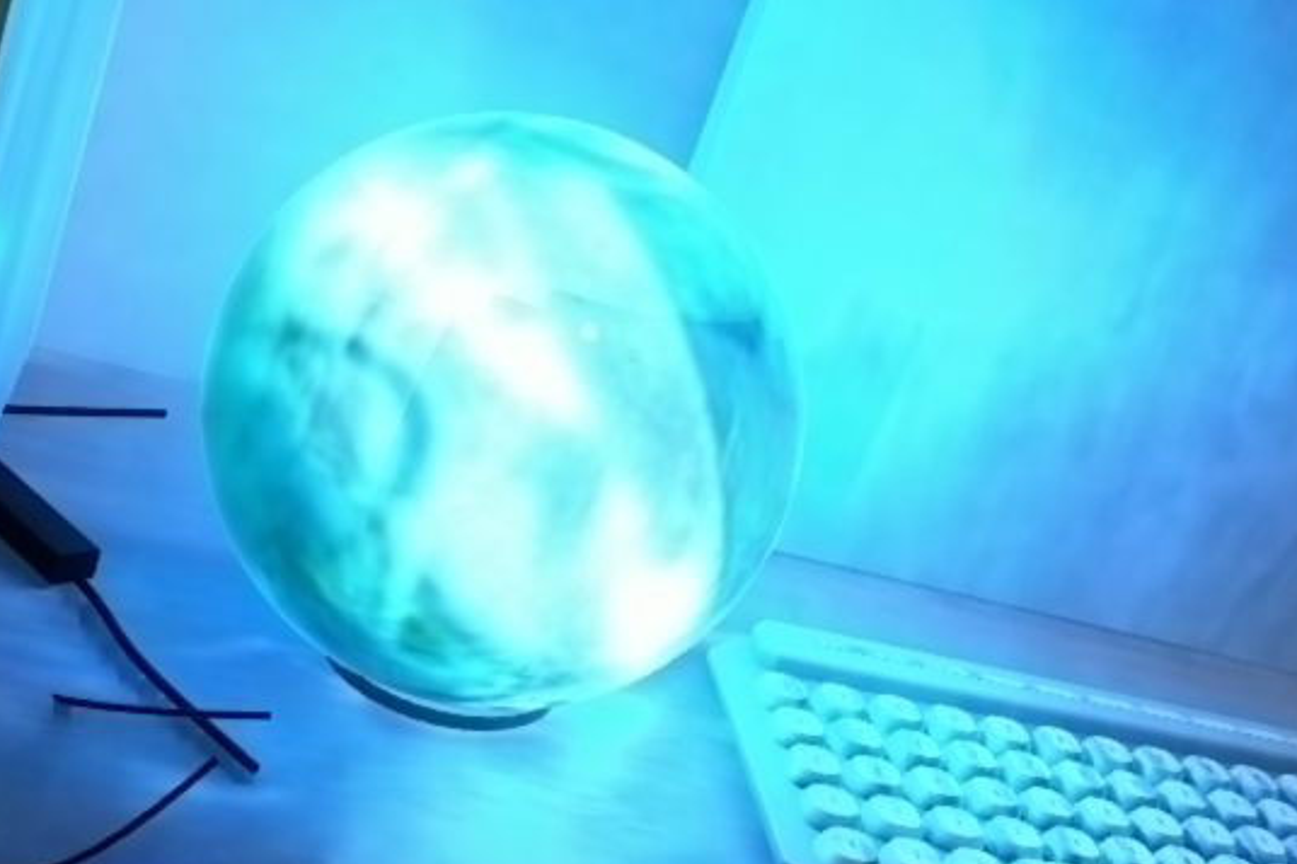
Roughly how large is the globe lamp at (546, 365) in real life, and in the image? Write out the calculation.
Actual size ≈ 13.4 cm
Endpoints: (289, 624), (714, 198)
Size in pixels = √((714 − 289)² + (624 − 198)²) = 602 px
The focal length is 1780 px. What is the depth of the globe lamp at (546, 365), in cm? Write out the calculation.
Distance from the camera = focal length × actual size / size in pixels = 1780 × 13.4 / 602 = 39.6 cm
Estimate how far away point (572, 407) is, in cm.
36.9
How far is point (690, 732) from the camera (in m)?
0.453
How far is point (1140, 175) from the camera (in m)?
0.557
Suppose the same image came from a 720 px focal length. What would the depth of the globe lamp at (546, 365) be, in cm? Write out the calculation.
Distance from the camera = focal length × actual size / size in pixels = 720 × 13.4 / 602 = 16.0 cm
